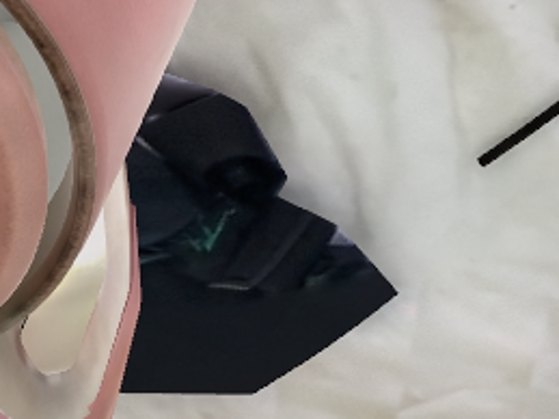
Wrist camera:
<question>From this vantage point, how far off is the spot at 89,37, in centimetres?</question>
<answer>24.6 cm</answer>
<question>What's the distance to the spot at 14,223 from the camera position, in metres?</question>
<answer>0.243 m</answer>
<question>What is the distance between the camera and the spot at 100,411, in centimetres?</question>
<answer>34.7 cm</answer>
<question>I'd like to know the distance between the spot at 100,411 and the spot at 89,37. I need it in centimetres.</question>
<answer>13.9 cm</answer>
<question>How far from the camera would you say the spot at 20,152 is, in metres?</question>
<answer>0.234 m</answer>
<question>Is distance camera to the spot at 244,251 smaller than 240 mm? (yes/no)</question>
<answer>No</answer>
